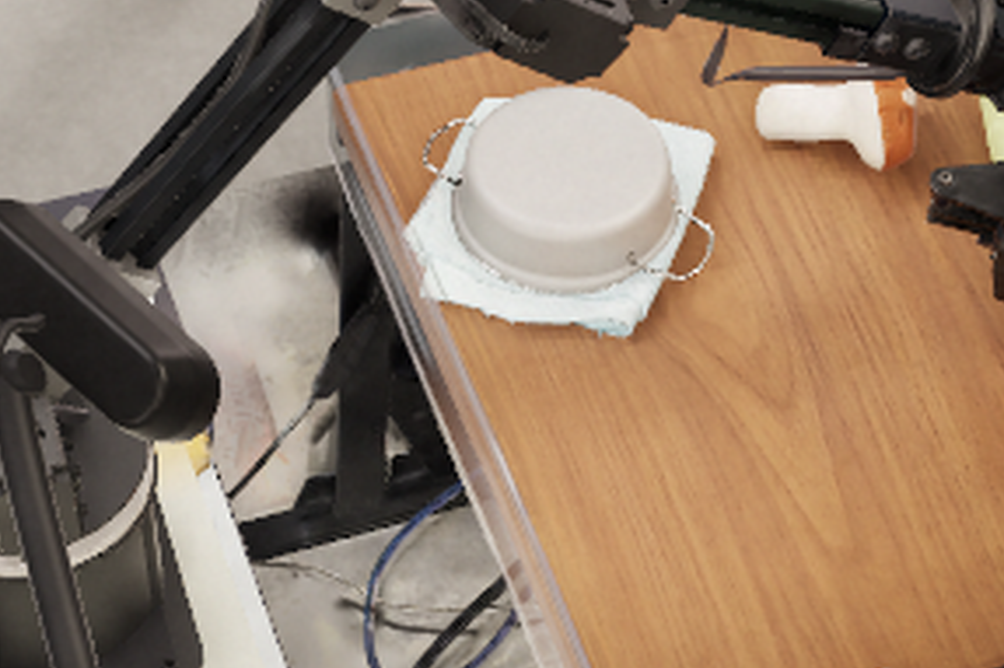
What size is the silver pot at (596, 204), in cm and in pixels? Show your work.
Actual size ≈ 9.6 cm
Opposite edges: (463, 248), (670, 154)
Apparent size = √((670 − 463)² + (248 − 154)²) = 227 px
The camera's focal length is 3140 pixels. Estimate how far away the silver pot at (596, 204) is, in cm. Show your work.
Depth = focal length × actual size / apparent size = 3140 × 9.6 / 227 = 132.8 cm
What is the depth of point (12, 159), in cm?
226.6
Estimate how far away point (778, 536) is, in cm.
127.3
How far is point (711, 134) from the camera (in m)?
1.395
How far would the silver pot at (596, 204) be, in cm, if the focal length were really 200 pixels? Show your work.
Depth = focal length × actual size / apparent size = 200 × 9.6 / 227 = 8.5 cm
